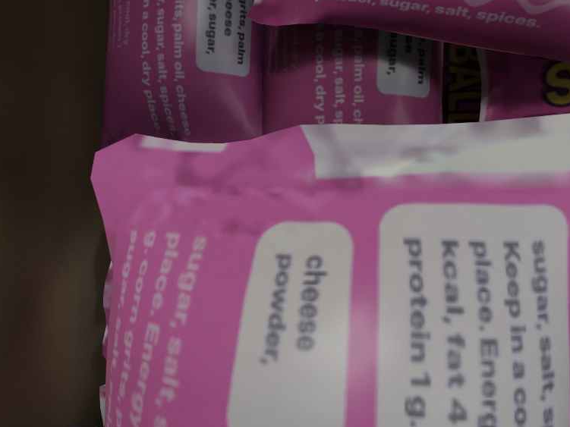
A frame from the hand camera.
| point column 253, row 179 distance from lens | 64 mm |
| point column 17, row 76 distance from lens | 143 mm |
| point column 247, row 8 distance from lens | 155 mm |
